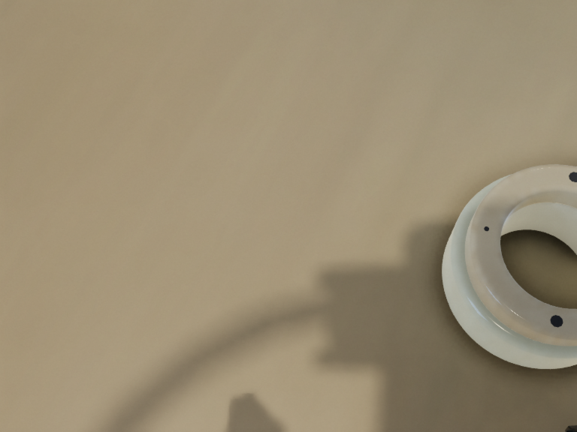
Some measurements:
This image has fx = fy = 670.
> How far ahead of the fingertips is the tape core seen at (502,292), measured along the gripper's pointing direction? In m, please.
Something like 0.046 m.
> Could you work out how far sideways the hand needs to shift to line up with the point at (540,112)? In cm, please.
5.9 cm right to line up with the point at (540,112).
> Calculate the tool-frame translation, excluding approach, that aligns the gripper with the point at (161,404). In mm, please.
The alignment correction needed for the point at (161,404) in the gripper's frame is 39 mm left and 32 mm down.
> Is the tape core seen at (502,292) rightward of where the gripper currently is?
yep
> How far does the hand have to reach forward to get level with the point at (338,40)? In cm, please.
Approximately 12.6 cm.
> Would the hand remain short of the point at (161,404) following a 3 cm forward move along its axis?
yep
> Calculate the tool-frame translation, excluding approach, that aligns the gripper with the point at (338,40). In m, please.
The in-plane displacement from the gripper axis to the point at (338,40) amounts to 0.005 m right and 0.041 m up.
